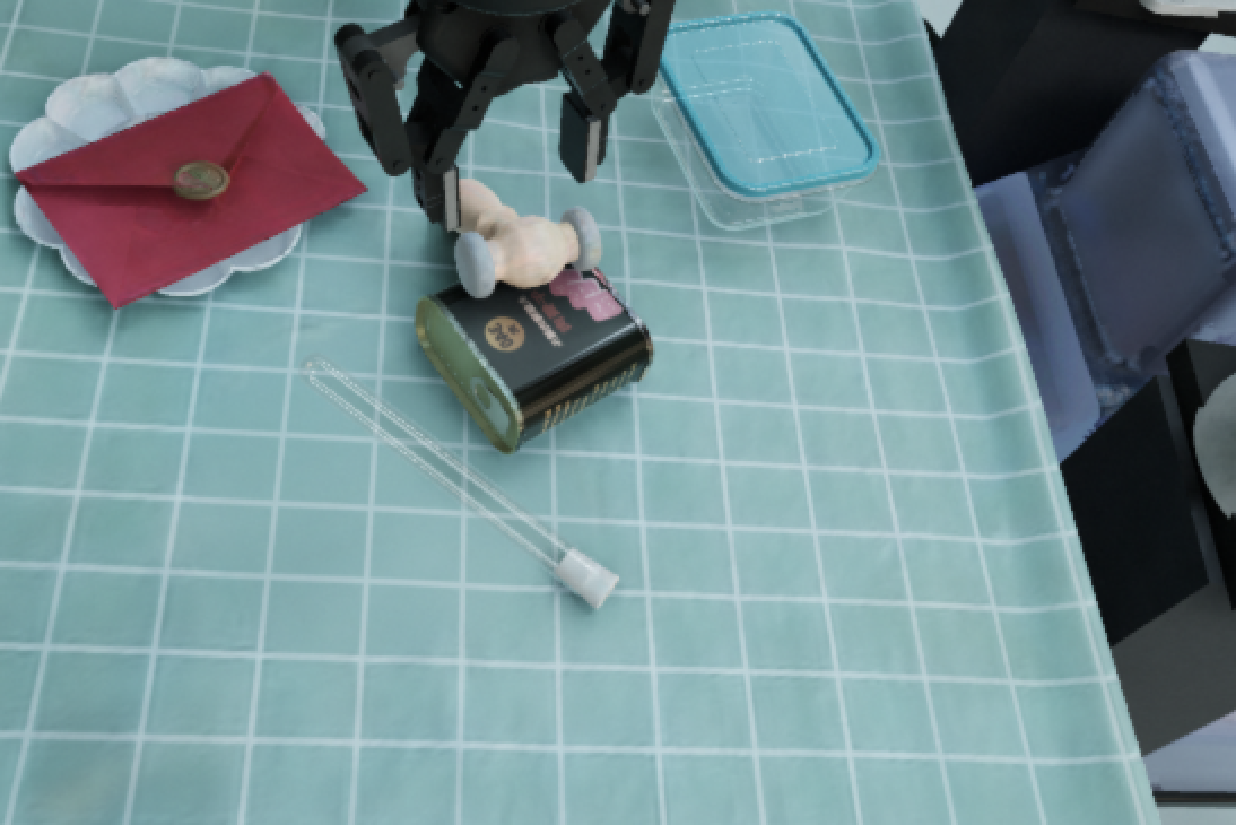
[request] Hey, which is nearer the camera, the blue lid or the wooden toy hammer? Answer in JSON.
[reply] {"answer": "wooden toy hammer"}
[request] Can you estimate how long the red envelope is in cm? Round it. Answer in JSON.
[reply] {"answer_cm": 16}
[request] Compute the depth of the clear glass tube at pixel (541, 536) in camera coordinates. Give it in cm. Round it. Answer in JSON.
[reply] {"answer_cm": 64}
